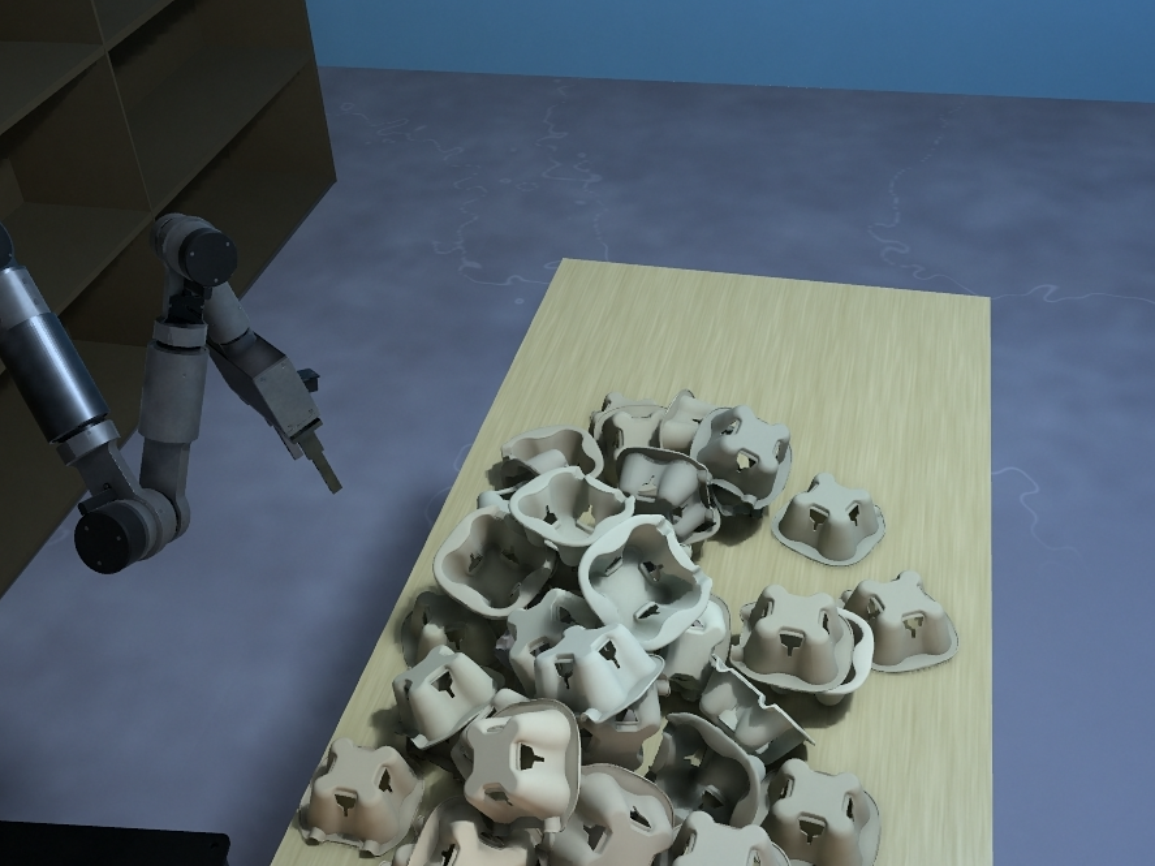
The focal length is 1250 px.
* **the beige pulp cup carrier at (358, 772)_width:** 0.1 m.
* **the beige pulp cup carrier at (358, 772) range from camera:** 1.1 m.
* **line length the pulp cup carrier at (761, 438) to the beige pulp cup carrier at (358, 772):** 0.5 m.
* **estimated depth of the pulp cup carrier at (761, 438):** 1.3 m.
